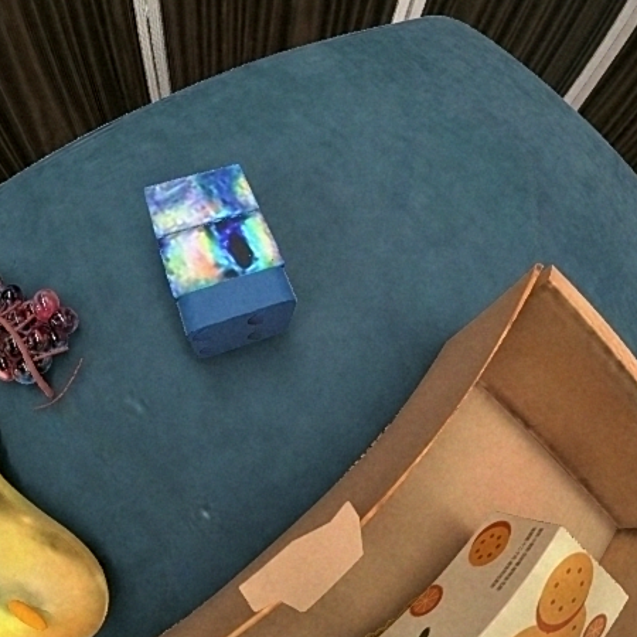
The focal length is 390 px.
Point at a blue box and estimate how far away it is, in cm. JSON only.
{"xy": [222, 244], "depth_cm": 20.4}
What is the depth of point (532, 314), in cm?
17.2
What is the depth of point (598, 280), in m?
0.291
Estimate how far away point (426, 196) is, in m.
0.312
